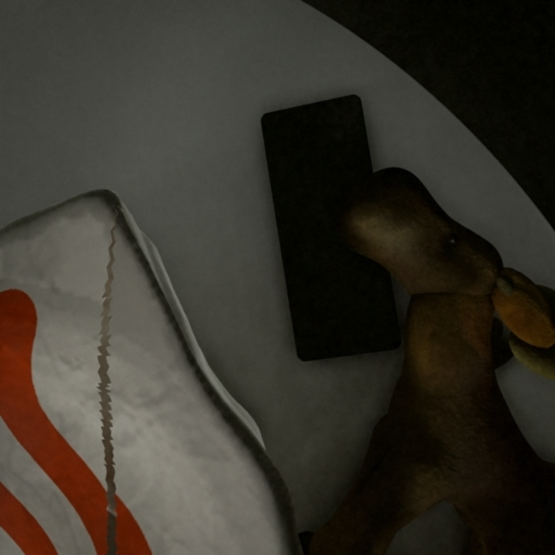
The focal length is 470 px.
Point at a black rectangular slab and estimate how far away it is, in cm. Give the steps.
Pixel: (347, 307)
Edge pixels: (308, 104), (350, 355)
Size in the image = √((350 − 308)² + (355 − 104)²) = 254 px
Actual size ≈ 12.3 cm
Depth = focal length × actual size / size in the image = 470 × 12.3 / 254 = 22.8 cm
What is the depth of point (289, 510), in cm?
15.6
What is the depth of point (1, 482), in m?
0.192
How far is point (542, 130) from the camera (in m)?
1.245
